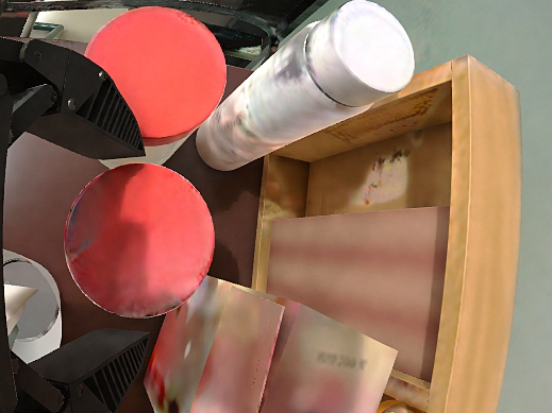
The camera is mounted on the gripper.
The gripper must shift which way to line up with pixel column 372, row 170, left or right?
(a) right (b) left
a
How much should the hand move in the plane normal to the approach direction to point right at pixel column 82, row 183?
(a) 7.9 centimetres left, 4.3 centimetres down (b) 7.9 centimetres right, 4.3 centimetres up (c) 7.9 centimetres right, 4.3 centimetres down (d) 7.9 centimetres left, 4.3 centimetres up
d
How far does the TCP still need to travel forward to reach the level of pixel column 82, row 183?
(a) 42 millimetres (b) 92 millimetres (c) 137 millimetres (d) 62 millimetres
d
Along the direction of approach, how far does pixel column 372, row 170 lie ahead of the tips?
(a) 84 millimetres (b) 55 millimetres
a
